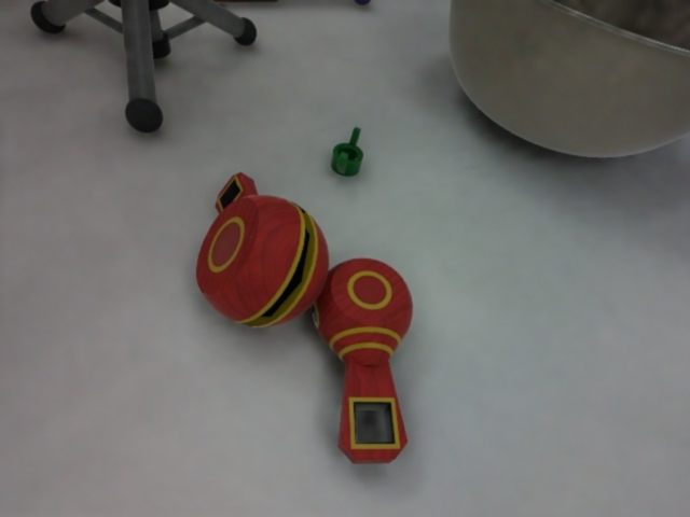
Now find how far the wing nut at (343, 159) is from the surface at (552, 68). Answer in centimeters.
approx. 12.6 centimeters
Now find how far the block at (283, 249) is from the tripod at (138, 23). Answer in centimeters.
approx. 17.8 centimeters
Now find how far the surface at (197, 293) is from the surface at (7, 492). Answer in centimeters.
approx. 8.3 centimeters
Now find how far the surface at (336, 109) is from the surface at (1, 320). Answer in centimeters.
approx. 21.7 centimeters
Now find how far the surface at (468, 106) is from the surface at (518, 381). Answer in centimeters.
approx. 22.4 centimeters
Camera-wise, the block at (283, 249) or the wing nut at (343, 159), which is closer?
the block
Between the tripod at (138, 23) and the surface at (468, 106), which is nearer the lens?
the tripod at (138, 23)
What's the camera's distance to the surface at (336, 109) (centimeters)?
approx. 26.8 centimeters
